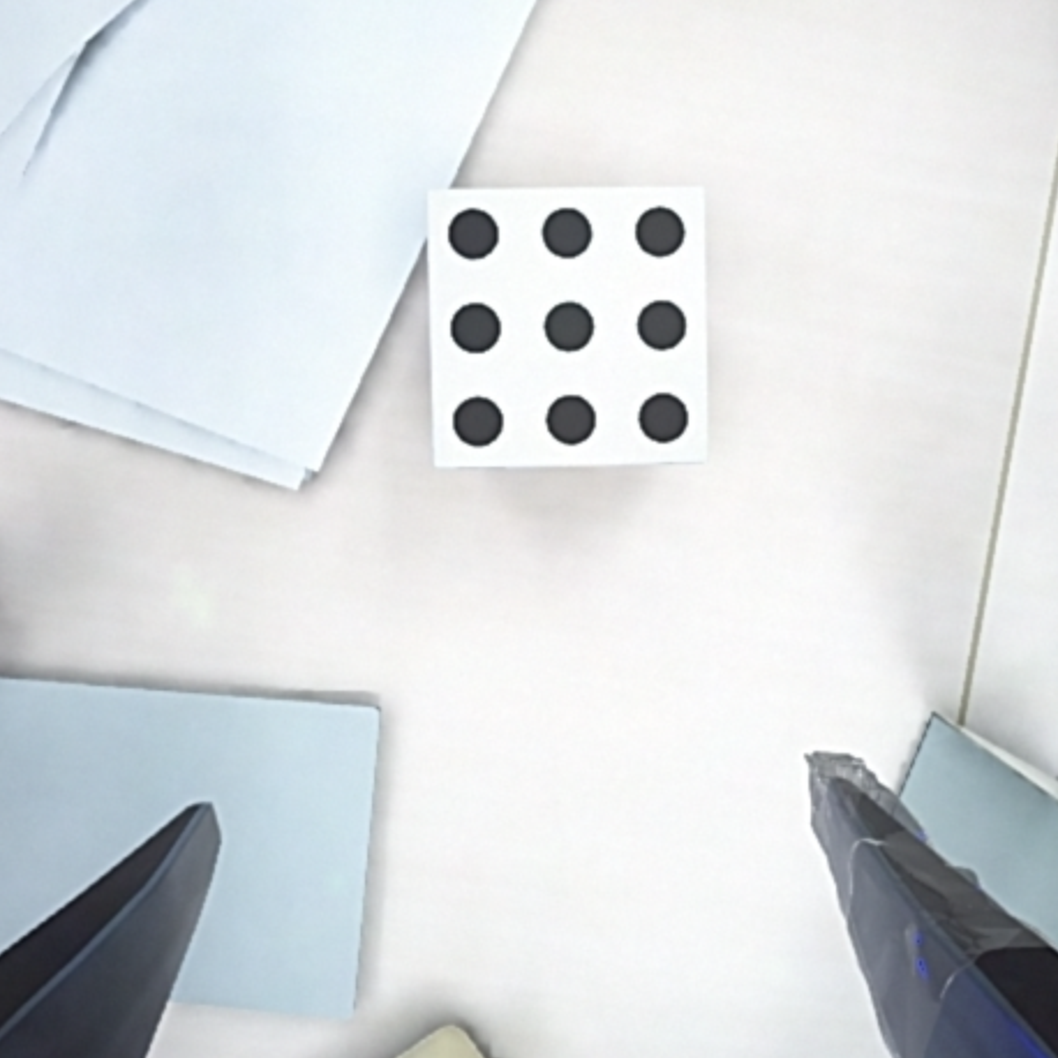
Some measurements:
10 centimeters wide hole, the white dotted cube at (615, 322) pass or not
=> Yes
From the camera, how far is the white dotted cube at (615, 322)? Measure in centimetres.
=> Around 14 centimeters
